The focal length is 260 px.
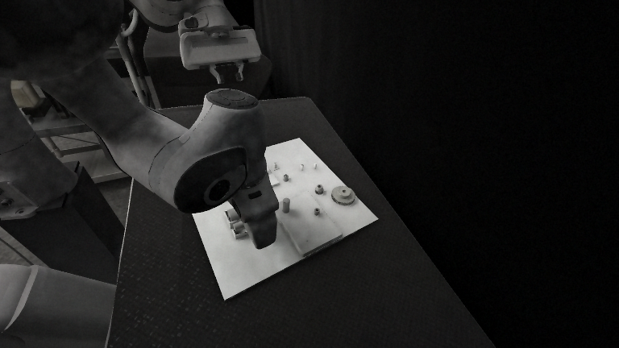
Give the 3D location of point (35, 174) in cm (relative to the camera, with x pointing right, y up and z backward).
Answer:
(-59.0, -0.1, -55.6)

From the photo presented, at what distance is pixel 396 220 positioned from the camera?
0.643 m

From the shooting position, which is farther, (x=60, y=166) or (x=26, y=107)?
(x=26, y=107)

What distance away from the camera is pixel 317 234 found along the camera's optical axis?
1.873 ft

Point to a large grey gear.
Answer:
[339, 196]

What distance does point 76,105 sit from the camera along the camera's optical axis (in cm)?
26.4

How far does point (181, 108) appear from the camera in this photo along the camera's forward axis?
0.943 metres

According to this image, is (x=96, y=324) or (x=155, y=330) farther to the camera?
(x=96, y=324)

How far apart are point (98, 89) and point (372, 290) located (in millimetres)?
528

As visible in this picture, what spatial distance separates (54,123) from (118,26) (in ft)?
5.593

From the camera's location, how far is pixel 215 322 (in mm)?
445

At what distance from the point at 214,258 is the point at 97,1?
46.7cm

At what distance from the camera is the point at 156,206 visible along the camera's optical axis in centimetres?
61.4

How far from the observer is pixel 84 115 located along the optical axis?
278 millimetres

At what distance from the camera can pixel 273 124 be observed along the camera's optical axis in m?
0.922

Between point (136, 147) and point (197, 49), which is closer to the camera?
point (136, 147)

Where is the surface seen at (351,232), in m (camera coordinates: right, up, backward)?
(0.096, -0.136, -0.600)

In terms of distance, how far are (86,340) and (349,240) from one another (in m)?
0.588
